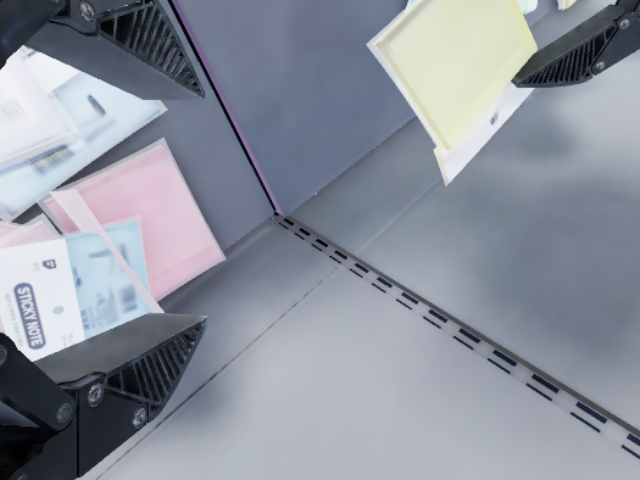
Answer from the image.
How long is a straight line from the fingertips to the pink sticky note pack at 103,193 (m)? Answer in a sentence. The pink sticky note pack at 103,193 sits 0.114 m from the gripper's fingertips.
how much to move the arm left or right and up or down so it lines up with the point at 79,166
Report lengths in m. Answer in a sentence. Lining up the fingers on the point at 79,166 means moving them 0.097 m left and 0.026 m up.
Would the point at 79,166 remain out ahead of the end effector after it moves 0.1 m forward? no
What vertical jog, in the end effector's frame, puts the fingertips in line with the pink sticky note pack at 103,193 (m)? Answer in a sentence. The up/down offset of the pink sticky note pack at 103,193 from the tool axis, in the gripper's own frame, is 0.010 m up.
